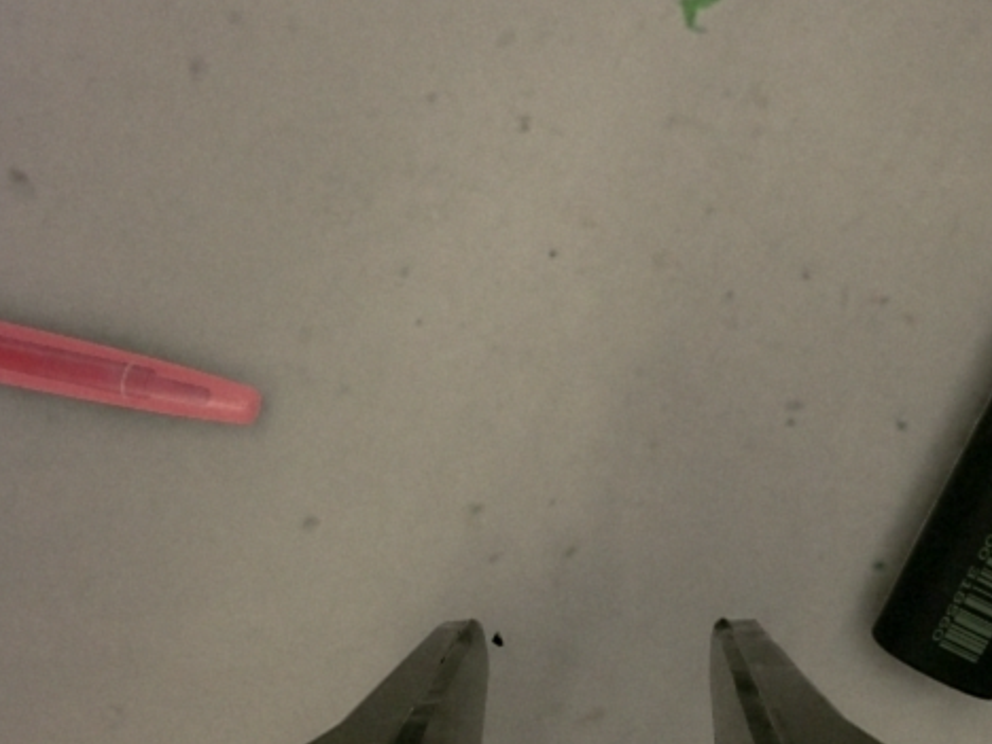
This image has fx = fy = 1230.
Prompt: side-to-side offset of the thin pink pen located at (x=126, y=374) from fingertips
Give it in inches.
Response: left by 3.0 inches

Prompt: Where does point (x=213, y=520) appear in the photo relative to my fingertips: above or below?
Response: above

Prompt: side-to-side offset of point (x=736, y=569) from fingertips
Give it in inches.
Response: right by 0.8 inches

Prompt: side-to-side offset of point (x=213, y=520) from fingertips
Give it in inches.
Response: left by 2.6 inches

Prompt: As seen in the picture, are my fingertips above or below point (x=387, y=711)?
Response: above

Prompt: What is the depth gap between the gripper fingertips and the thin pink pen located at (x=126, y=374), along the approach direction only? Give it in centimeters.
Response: about 6.0 centimeters

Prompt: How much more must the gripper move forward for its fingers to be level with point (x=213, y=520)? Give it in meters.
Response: about 0.050 meters

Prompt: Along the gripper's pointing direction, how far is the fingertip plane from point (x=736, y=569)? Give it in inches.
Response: about 1.7 inches

